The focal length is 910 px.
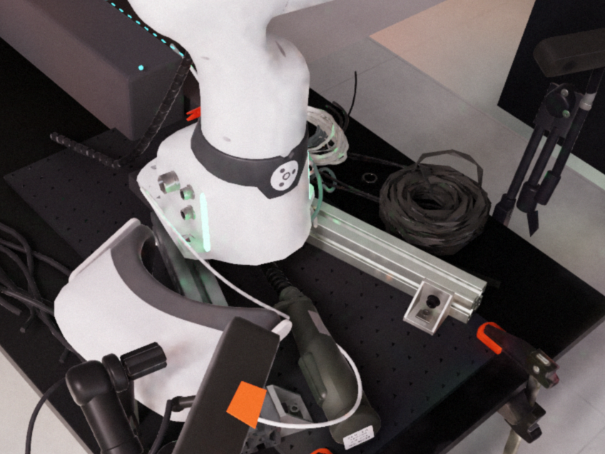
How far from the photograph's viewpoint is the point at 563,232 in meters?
2.288

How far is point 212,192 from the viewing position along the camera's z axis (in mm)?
970

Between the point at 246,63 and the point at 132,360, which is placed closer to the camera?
the point at 132,360

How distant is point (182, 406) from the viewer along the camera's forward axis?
548mm

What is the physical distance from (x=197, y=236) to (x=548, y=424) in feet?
3.674

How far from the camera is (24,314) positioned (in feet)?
3.388

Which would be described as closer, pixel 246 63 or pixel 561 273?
pixel 246 63

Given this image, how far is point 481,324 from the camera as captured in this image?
41.47 inches

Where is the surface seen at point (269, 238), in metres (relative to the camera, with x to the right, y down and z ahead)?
(-0.036, 0.012, 1.005)

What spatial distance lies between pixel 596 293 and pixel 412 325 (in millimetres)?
253

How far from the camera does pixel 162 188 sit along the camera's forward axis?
1.043m

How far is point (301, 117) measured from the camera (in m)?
0.932

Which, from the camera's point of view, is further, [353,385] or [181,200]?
[181,200]

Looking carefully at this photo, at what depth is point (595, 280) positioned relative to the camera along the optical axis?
2173 millimetres

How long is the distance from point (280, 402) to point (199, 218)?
0.761 feet

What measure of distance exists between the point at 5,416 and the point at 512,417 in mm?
1141

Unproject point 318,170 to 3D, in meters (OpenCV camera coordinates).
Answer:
(0.021, -0.074, 1.207)

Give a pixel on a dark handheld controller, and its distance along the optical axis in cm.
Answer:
[330,395], 90.7 cm
